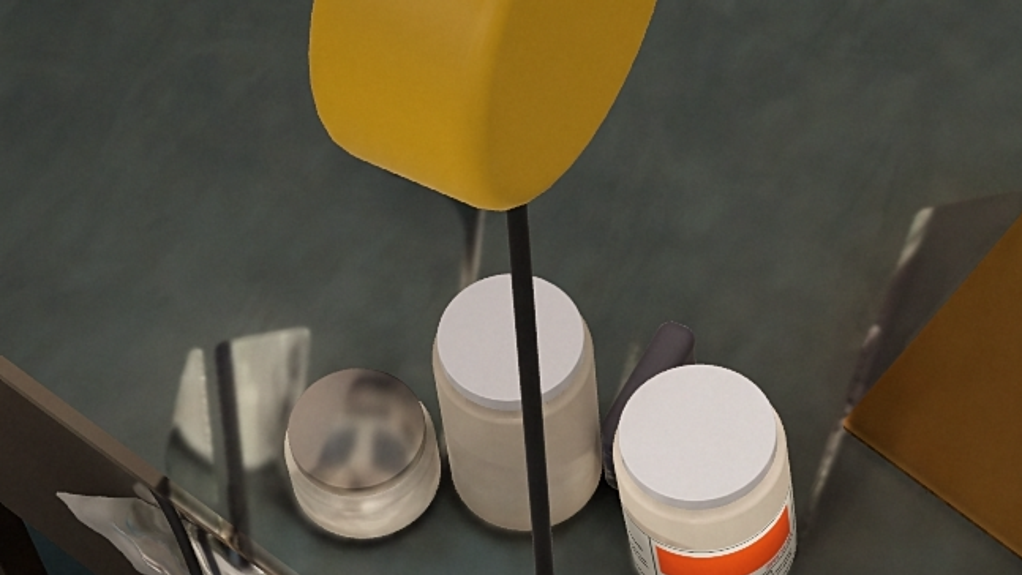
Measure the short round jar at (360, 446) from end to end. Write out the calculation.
True size ≈ 9.3 cm
Edge pixels: (339, 371), (385, 535)
Size in the image = √((385 − 339)² + (535 − 371)²) = 170 px
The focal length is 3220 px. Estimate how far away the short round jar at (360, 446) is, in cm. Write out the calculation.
Depth = focal length × true size ÷ size in the image = 3220 × 9.3 ÷ 170 = 176.2 cm
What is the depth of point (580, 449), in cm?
172.0
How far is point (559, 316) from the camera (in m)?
1.669
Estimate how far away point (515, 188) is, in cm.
65.6
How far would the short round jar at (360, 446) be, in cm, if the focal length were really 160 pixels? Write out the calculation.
Depth = focal length × true size ÷ size in the image = 160 × 9.3 ÷ 170 = 8.8 cm
